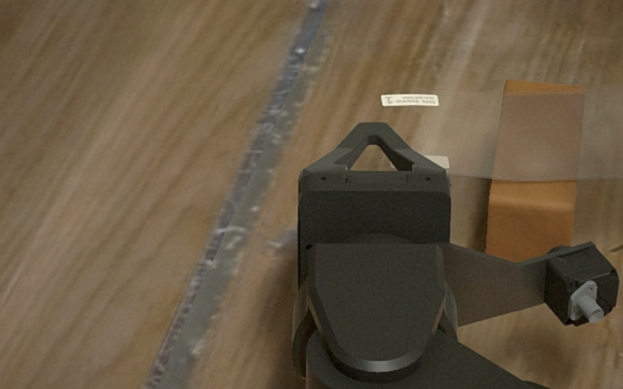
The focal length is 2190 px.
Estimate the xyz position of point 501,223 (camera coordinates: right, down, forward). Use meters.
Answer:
(0.090, 0.014, 1.036)

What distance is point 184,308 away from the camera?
3.451 ft

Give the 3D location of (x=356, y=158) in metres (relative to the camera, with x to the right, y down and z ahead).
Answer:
(0.021, -0.017, 1.014)

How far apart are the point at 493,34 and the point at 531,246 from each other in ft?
0.724

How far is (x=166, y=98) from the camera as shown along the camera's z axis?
3.886 feet

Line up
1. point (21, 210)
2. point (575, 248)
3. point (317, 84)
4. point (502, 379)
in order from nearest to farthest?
point (502, 379) → point (575, 248) → point (21, 210) → point (317, 84)

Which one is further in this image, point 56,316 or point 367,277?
point 56,316

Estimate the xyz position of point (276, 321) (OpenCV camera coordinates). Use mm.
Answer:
(-17, 61, 1044)

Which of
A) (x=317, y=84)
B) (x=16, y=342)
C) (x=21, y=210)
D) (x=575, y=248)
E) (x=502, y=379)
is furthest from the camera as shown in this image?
(x=317, y=84)

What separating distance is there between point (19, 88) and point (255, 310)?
225 millimetres

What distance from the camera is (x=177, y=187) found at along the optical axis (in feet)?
3.688

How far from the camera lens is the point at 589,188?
1.123 m

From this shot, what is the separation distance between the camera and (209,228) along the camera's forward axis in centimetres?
109.8

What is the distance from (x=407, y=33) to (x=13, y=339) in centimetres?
32.1

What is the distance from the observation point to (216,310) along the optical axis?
1050 millimetres

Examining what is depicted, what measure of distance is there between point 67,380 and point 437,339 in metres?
0.207

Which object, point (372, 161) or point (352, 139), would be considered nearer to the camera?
point (352, 139)

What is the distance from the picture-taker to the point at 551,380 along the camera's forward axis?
39.85 inches

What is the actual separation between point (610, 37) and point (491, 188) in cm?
22.8

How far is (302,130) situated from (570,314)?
0.255 m

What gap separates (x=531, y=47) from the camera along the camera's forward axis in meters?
1.221

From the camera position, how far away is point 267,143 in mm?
1153

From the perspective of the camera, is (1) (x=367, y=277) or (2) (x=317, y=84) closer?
(1) (x=367, y=277)
